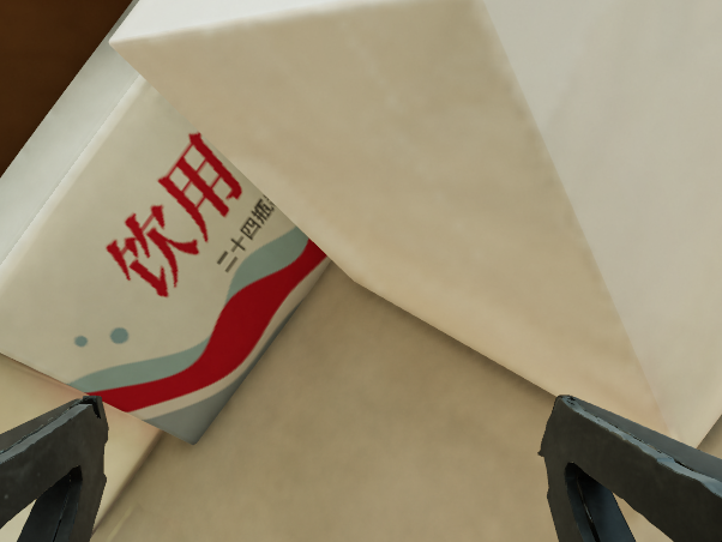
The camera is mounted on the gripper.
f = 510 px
> Tell me how far into the scene the spot at pixel (220,36) sits, measured from the camera.
139 millimeters.
> Tell me how far into the scene the spot at pixel (113,114) sits, measured from the camera.
306 millimeters.
> Is the pointing axis of your fingers within 50 millimeters of the spot at pixel (220,36)? True or false?
False.
> The gripper needs to line up with the spot at pixel (113,114); what side-to-side move does that take?
123 millimeters to the left.
